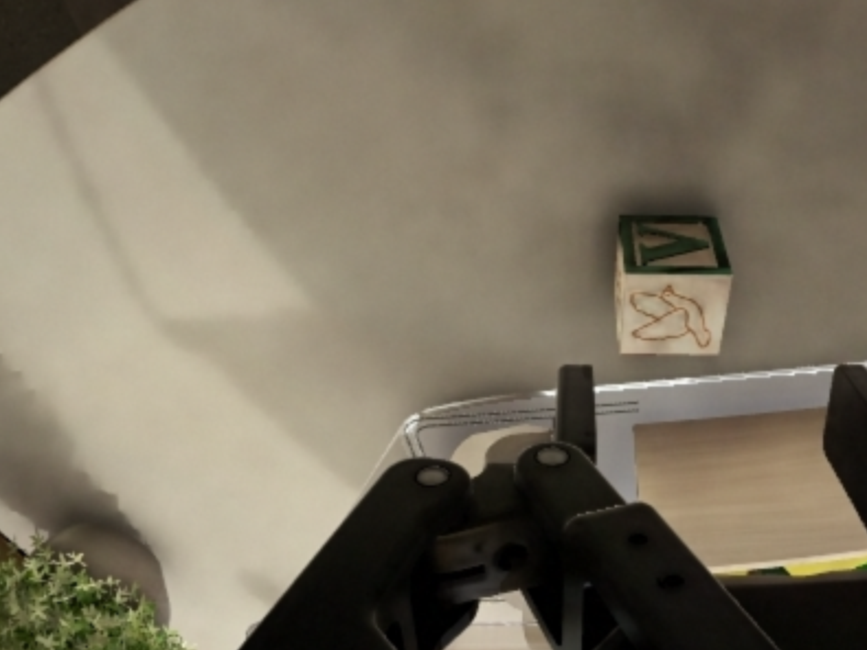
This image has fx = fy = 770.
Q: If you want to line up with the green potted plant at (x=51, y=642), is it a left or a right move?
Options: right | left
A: left
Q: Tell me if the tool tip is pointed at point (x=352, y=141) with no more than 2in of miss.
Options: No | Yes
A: No
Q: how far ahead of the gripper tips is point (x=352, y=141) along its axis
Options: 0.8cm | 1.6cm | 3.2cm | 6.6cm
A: 6.6cm
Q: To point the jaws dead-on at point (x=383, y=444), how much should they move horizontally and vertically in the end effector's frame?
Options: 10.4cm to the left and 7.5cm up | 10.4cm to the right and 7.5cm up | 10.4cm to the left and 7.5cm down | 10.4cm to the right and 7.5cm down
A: 10.4cm to the left and 7.5cm down
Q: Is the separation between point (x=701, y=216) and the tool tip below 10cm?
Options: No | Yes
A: Yes
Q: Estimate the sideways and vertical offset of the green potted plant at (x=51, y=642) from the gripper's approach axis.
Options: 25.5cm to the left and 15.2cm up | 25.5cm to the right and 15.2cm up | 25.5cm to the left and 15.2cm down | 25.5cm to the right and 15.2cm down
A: 25.5cm to the left and 15.2cm down
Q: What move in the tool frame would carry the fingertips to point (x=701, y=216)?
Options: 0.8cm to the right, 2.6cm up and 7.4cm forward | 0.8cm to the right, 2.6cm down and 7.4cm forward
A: 0.8cm to the right, 2.6cm up and 7.4cm forward
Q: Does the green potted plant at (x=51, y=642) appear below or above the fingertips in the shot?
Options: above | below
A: below
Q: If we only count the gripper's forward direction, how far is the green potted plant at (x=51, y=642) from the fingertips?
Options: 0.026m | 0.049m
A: 0.049m
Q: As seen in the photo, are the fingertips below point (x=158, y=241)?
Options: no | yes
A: yes
